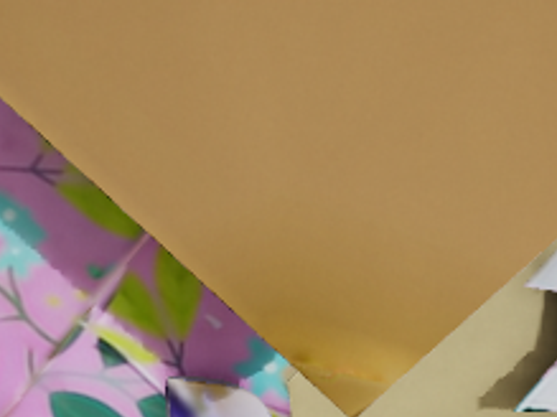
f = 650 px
how far away is the point at 395,199 from the camera in this shot
Answer in a sentence.
Answer: The distance between the lens and the point at 395,199 is 13.0 cm.
Tell me the distance between the camera and the point at 260,331. Answer in a sentence.
Answer: From where the picture was taken, the point at 260,331 is about 13.0 cm away.
distance from camera to the point at 80,49? Answer in a sentence.
Answer: In this image, the depth of the point at 80,49 is roughly 12.1 cm.
Is the point at 336,252 located more distant from the camera compared to the point at 476,331?
Answer: No
what depth is the point at 436,16 at
Answer in a sentence.
Answer: The point at 436,16 lies at roughly 12.7 cm from the camera.
